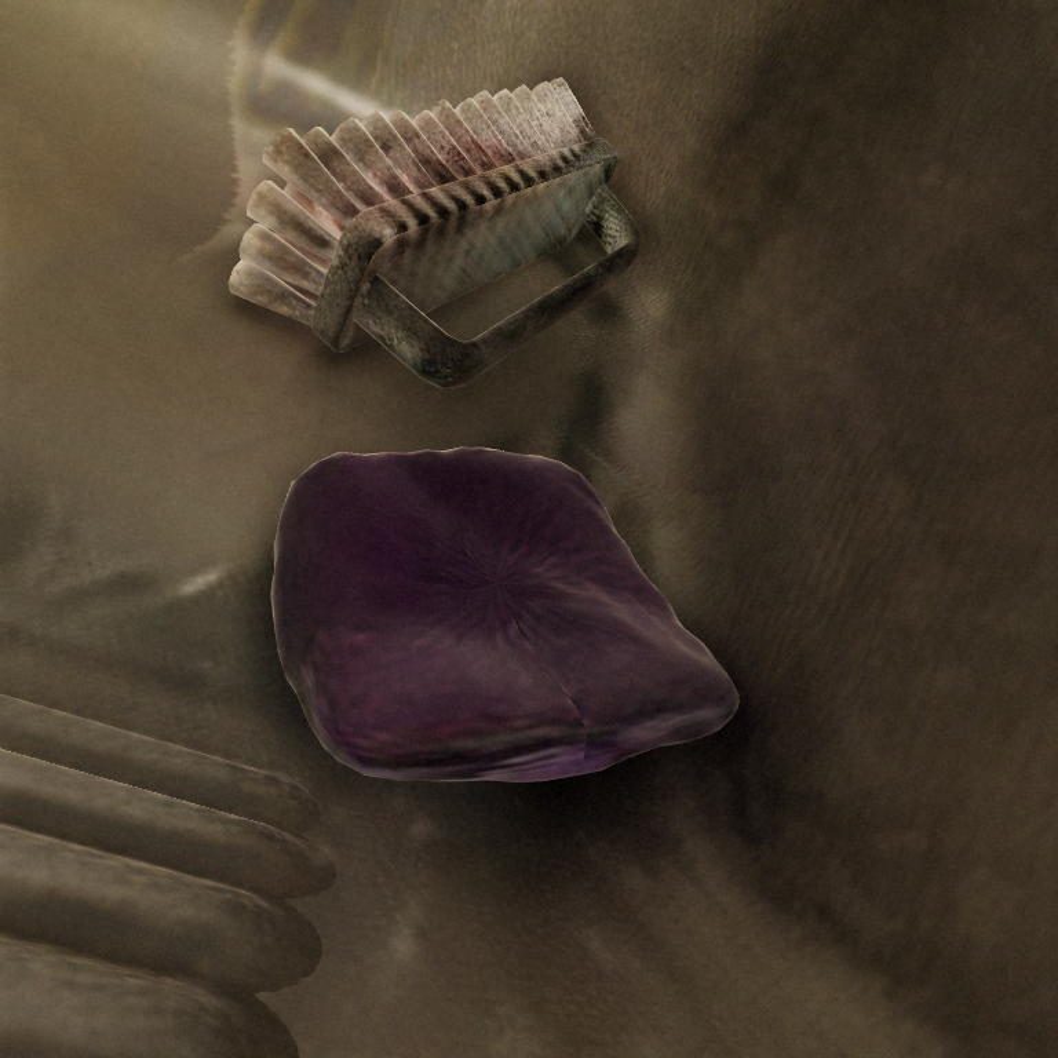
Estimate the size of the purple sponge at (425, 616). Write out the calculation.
Real size ~ 6.7 cm
Endpoints: (274, 623), (671, 607)
Size in the image = sqrt((671 - 274)**2 + (623 - 607)**2) = 397 px
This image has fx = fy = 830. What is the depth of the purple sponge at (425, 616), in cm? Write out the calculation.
Depth = focal length * real size / size in the image = 830 * 6.7 / 397 = 14.0 cm
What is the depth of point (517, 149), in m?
0.237
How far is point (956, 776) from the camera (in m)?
0.085
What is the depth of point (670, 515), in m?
0.181
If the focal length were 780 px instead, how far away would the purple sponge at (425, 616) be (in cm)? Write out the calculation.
Depth = focal length * real size / size in the image = 780 * 6.7 / 397 = 13.2 cm
